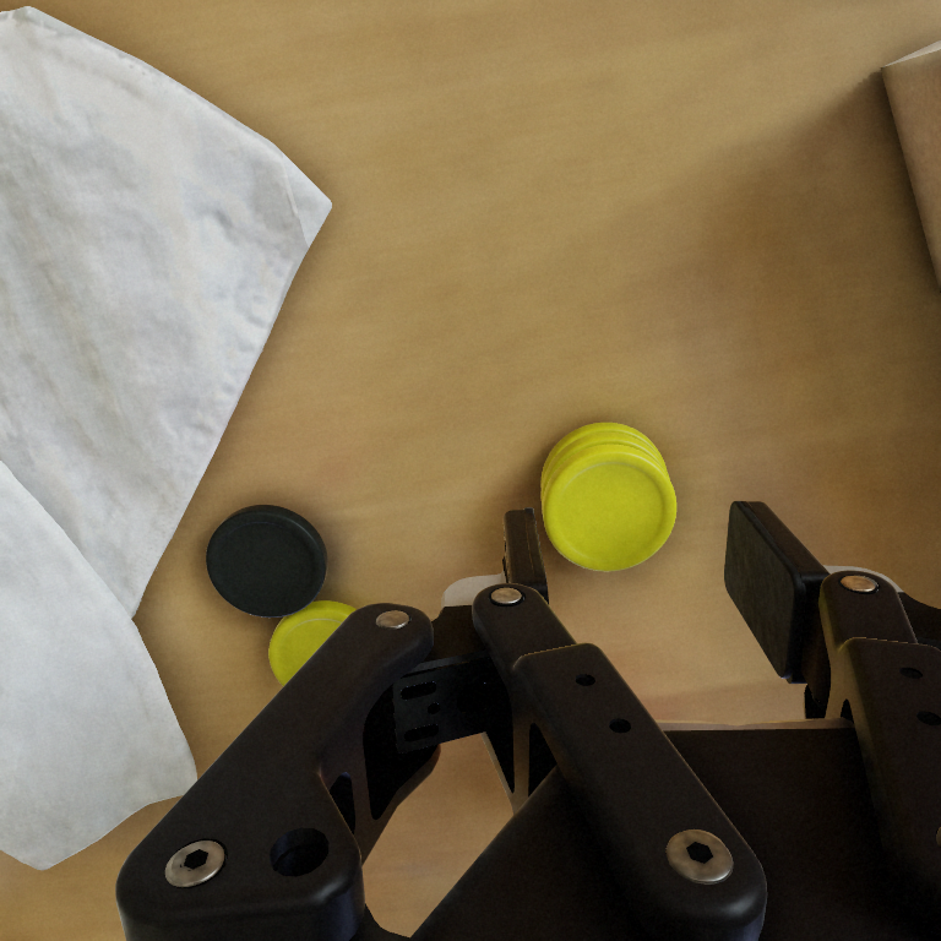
the black disc seen at (277, 555) forward distance from tips along the gripper's axis ... 2.4 centimeters
the yellow disc seen at (555, 462) forward offset from the jaw tips along the gripper's axis ... 1.9 centimeters
the surface at (452, 150) separation from fingertips ... 9.6 centimeters
range to the surface at (547, 246) from gripper tips ... 7.1 centimeters
claw alignment to the black disc seen at (277, 555) ... 8.7 centimeters to the left, 1.7 centimeters down
sideways alignment to the yellow disc seen at (555, 462) ... 1.5 centimeters to the left
